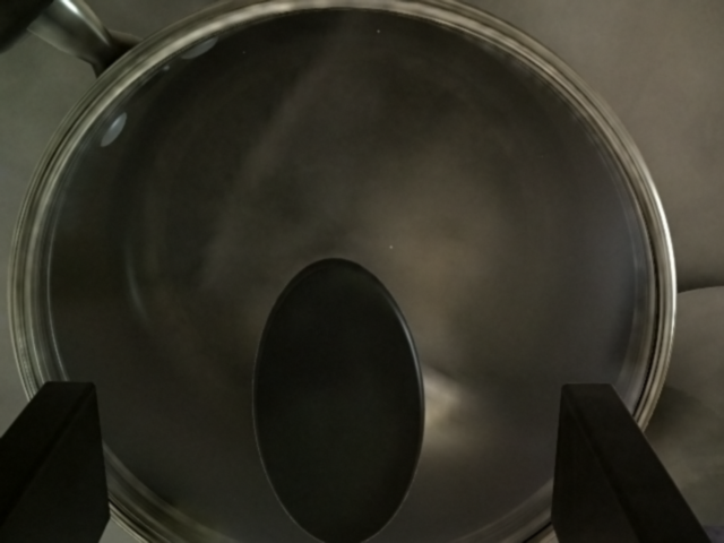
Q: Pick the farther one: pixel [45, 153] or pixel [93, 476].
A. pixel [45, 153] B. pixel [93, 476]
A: A
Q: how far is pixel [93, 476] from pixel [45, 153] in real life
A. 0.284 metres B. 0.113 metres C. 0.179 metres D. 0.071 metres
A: B
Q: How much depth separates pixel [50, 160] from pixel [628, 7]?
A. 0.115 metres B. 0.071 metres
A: B
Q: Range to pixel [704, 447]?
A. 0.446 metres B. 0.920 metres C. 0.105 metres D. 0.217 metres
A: D
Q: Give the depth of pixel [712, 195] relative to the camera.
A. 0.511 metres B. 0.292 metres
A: B
